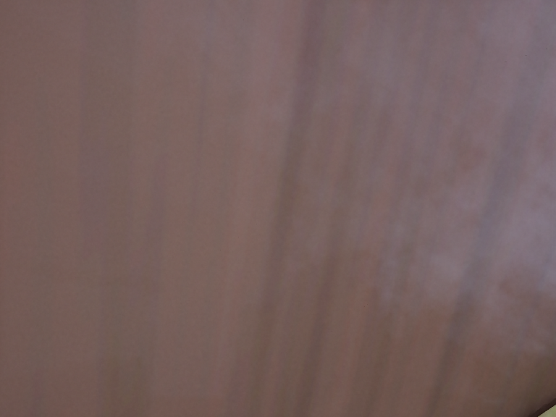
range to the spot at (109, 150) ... 34.5 centimeters
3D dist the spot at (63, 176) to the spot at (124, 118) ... 1.6 centimeters
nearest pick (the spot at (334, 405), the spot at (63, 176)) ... the spot at (63, 176)
